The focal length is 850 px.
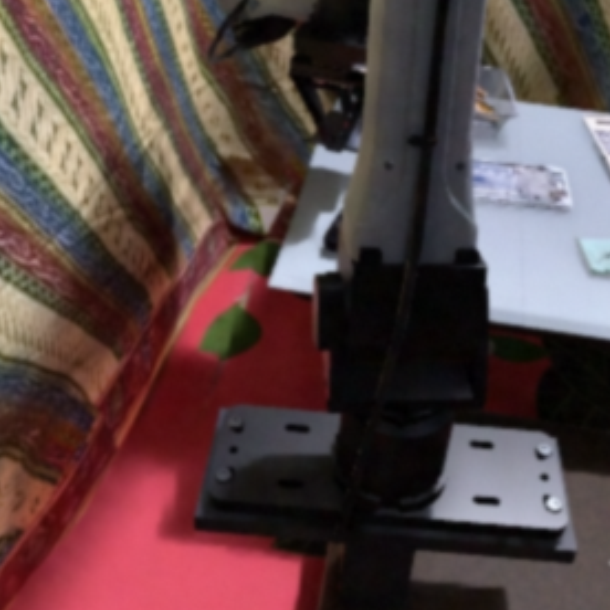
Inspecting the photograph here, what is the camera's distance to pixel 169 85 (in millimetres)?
773

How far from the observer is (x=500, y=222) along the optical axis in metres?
0.712

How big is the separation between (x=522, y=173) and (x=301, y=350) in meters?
0.291

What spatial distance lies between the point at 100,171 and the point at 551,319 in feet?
1.164

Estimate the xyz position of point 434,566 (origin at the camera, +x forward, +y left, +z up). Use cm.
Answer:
(57.6, -8.7, -17.1)

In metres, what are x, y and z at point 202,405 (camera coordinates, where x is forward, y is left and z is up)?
(0.827, 0.096, -0.093)

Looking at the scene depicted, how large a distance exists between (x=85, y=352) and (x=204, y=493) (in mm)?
233

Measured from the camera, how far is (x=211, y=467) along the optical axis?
50.5 centimetres

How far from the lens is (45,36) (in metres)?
0.528

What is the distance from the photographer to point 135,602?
672mm

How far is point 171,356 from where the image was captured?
87.6 centimetres

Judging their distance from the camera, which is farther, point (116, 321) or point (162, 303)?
point (162, 303)

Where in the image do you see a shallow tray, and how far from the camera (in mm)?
(589, 253), 680 mm

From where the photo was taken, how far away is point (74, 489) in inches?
27.74

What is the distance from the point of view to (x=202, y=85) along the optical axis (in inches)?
34.50

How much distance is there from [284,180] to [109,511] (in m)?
0.424
